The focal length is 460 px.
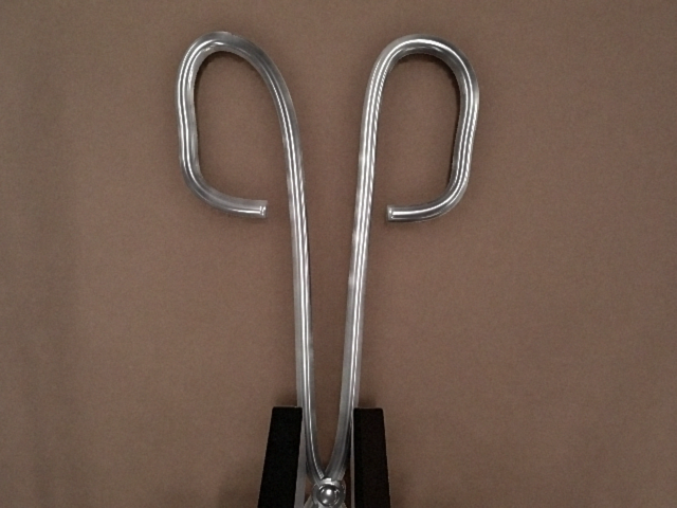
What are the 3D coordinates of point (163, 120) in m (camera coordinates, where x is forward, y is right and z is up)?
(0.124, -0.047, 0.036)

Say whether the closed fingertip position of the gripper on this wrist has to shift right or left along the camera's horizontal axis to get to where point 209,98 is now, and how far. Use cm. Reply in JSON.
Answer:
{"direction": "left", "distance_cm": 3.1}

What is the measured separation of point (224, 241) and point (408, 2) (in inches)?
3.18

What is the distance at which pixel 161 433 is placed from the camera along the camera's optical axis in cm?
12.3

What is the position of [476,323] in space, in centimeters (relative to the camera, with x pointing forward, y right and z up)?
(12.3, 3.7, -1.8)

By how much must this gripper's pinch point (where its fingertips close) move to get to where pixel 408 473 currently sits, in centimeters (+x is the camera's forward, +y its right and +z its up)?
(0.8, 2.2, -1.3)

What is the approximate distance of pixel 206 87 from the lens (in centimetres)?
12.4

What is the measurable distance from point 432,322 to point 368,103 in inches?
2.34

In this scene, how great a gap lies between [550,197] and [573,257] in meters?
0.017

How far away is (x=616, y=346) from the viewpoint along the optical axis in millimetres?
123

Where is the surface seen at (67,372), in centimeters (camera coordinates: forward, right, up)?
(12.3, -7.2, -3.1)

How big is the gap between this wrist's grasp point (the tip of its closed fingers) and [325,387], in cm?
1.2

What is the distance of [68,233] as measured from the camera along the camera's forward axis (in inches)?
4.87

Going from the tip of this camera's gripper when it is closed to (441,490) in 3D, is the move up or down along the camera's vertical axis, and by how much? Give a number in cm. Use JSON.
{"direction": "down", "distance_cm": 1.8}

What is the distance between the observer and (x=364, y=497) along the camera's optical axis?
9.0cm

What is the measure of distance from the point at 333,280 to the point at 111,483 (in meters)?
0.080

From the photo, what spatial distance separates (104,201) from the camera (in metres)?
0.124

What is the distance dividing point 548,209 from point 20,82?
145 millimetres

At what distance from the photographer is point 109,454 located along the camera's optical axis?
0.404 feet

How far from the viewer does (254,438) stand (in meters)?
0.123

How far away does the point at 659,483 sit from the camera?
123mm
